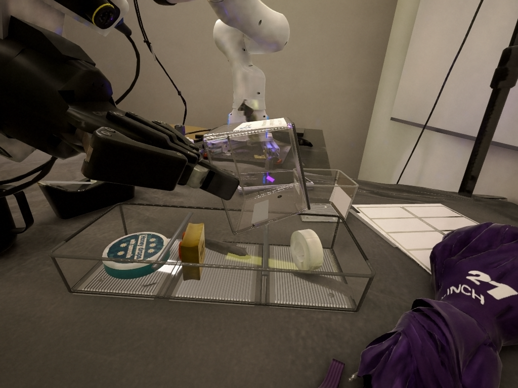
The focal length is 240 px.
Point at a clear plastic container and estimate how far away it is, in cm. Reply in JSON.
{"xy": [250, 147], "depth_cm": 20.1}
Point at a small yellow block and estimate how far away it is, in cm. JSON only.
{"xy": [196, 253], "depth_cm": 27.4}
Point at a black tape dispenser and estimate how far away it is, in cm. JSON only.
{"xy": [81, 192], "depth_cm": 41.7}
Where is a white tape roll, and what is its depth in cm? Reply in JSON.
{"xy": [303, 257], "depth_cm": 32.0}
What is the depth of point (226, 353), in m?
0.214
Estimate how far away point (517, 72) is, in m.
0.489
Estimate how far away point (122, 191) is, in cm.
47.9
